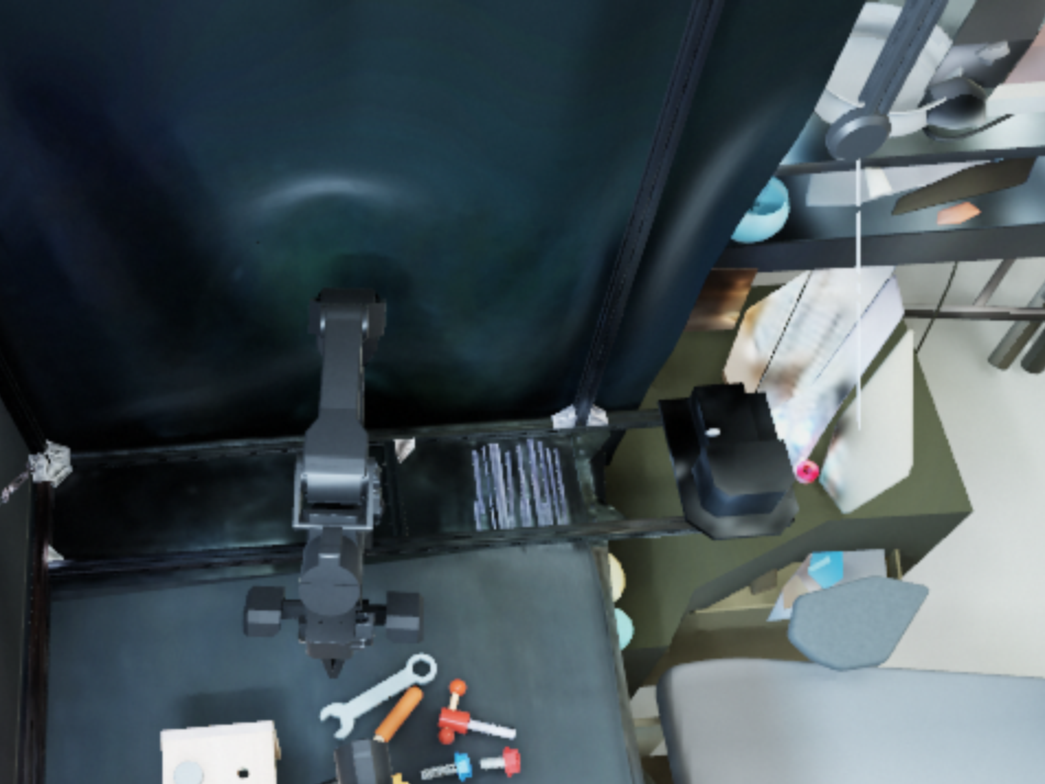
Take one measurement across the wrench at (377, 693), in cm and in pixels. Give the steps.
Actual span ≈ 14.1 cm
Endpoints: (340, 719), (432, 658)
Span in the image = √((432 − 340)² + (719 − 658)²) = 110 px
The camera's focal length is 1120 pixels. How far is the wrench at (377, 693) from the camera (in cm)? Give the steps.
Distance = focal length × actual span ÷ span in the image = 1120 × 14.1 ÷ 110 = 143.6 cm
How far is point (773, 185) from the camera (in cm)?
172.0
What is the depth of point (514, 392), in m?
1.597
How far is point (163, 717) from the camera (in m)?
1.415
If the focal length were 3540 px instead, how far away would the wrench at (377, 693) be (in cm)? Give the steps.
Distance = focal length × actual span ÷ span in the image = 3540 × 14.1 ÷ 110 = 453.8 cm
